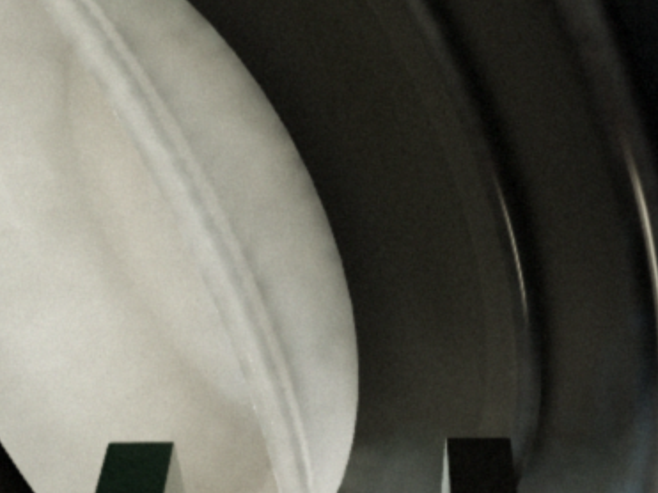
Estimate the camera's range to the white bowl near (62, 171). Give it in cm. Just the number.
20.7
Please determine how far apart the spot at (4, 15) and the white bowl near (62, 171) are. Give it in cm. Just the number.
3.4
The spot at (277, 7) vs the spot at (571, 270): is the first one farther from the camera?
Yes
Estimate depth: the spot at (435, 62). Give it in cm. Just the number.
11.7
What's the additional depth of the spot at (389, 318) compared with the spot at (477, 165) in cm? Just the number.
3.0
